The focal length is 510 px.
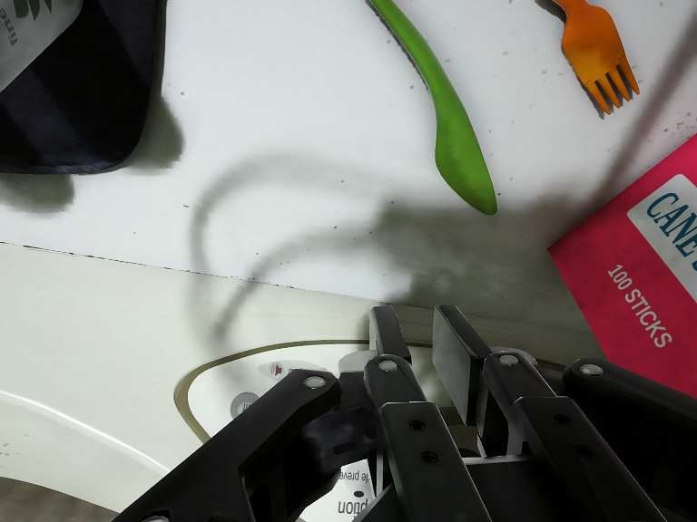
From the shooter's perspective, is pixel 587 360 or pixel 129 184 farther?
pixel 129 184

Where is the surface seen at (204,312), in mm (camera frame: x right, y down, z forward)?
(-87, 31, 312)

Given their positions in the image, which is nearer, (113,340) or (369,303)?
(113,340)

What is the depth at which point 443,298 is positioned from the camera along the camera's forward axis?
0.361m

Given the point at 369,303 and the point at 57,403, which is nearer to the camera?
the point at 57,403

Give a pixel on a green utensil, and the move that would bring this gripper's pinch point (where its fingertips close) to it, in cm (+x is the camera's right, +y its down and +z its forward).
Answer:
(465, 167), offset (4.3, -7.5, 11.1)

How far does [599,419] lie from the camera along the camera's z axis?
0.388 feet

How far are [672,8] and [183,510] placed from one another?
0.288 metres

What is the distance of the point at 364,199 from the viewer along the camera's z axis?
299mm

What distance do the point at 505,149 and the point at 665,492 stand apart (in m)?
0.209

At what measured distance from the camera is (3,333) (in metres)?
0.278

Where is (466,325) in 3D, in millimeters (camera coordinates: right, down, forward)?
(35, 19, 152)

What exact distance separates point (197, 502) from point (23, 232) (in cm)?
27.1

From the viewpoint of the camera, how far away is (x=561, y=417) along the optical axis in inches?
3.82

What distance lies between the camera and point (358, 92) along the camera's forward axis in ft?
0.838

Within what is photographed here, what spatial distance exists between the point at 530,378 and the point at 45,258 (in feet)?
0.937

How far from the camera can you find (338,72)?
0.813 ft

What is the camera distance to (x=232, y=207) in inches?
11.59
